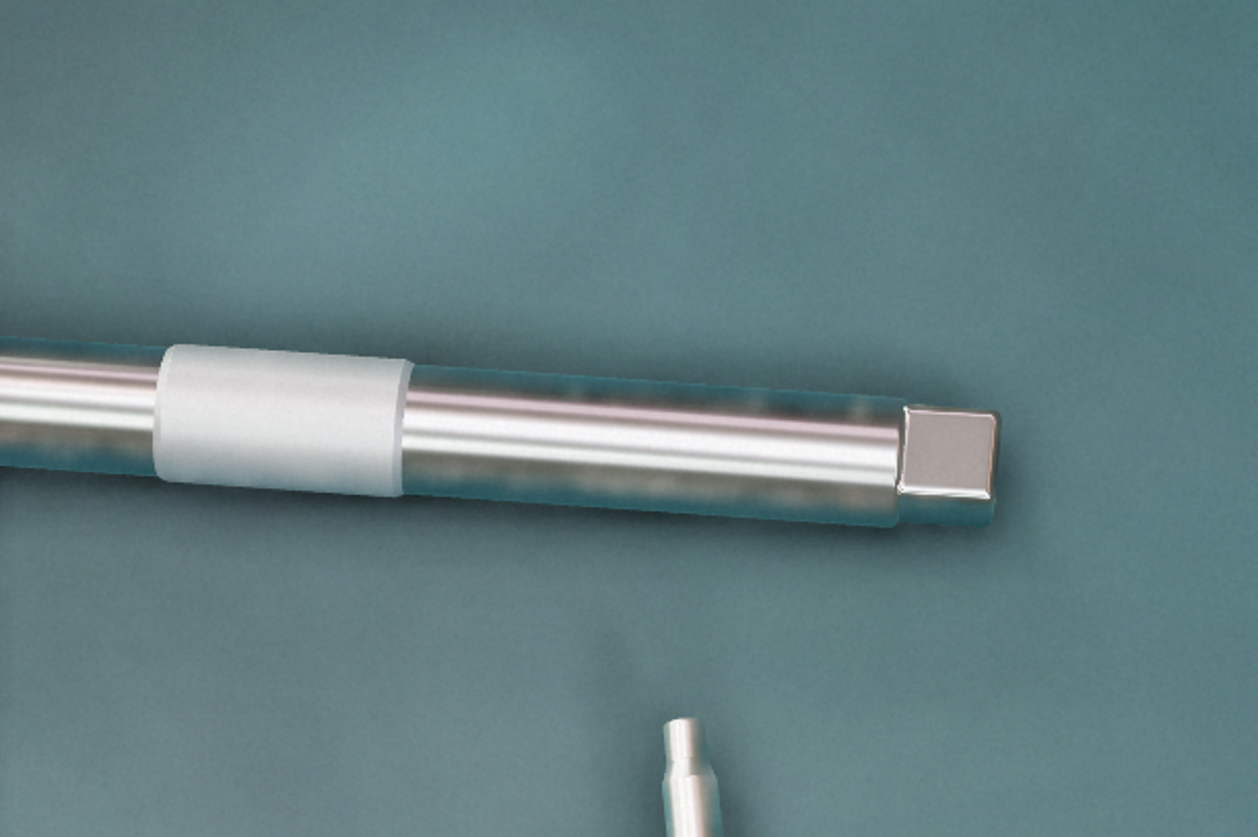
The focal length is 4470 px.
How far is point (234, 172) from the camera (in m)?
0.442
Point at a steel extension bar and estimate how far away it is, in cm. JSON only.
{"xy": [644, 421], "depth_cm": 42.2}
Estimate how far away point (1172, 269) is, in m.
0.438
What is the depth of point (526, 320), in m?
0.438
